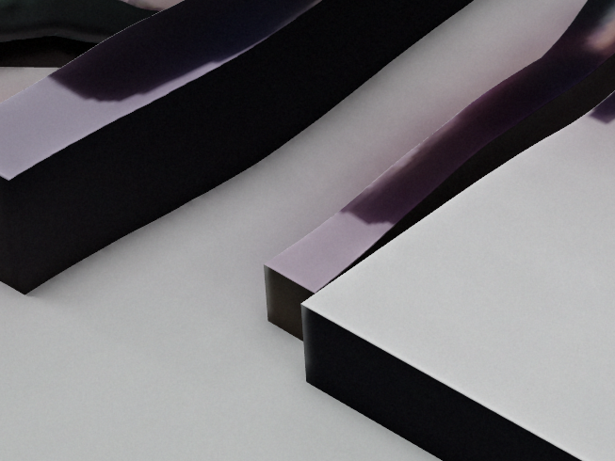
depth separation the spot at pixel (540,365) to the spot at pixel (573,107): 0.23 meters
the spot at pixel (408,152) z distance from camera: 1.60 meters
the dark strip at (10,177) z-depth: 1.53 meters
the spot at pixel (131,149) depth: 1.59 meters
